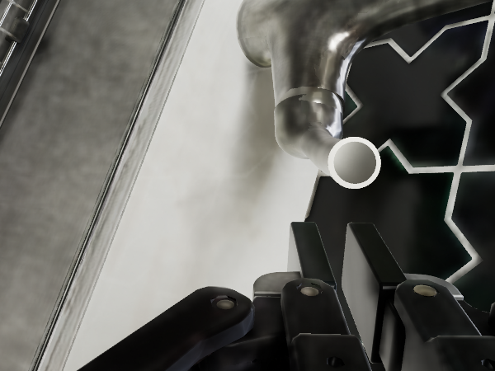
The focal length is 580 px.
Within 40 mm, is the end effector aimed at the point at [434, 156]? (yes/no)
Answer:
no
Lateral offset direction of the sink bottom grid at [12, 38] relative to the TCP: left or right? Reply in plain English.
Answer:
For the sink bottom grid, it's left.
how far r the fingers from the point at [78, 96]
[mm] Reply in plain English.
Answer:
It's 281 mm.
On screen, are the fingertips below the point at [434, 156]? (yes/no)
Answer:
Yes.
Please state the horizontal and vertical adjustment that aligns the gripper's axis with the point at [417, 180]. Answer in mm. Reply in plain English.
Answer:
In the gripper frame, pointing the fingers straight at the point at [417, 180] calls for a shift of 87 mm to the right and 42 mm down.
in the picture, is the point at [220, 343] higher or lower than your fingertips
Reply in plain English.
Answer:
In the picture, the point at [220, 343] appears lower than the fingertips.
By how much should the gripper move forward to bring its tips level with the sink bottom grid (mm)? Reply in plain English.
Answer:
The sink bottom grid is 357 mm ahead.
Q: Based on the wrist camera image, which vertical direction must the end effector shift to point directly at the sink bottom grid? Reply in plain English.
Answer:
Up in the wrist-cam view.
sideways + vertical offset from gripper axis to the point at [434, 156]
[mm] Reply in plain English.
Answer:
To line the gripper up with the point at [434, 156] in its own frame, it should move 97 mm to the right and 28 mm down.
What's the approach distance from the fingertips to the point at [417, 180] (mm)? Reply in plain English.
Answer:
184 mm more.
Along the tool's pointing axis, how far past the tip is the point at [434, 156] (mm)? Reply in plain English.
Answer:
Approximately 189 mm.
